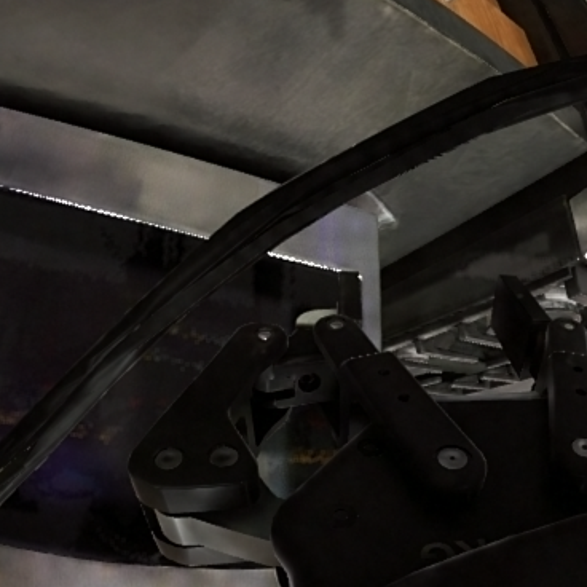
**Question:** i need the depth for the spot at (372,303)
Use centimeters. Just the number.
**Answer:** 32.8

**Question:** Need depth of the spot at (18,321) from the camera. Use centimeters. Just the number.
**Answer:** 22.7

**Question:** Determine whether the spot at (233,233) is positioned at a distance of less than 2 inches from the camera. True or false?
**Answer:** False.

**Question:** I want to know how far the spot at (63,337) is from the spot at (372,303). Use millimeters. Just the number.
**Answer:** 205

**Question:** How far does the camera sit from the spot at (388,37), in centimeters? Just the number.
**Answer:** 23.0

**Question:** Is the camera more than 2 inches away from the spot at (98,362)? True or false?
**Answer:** True.

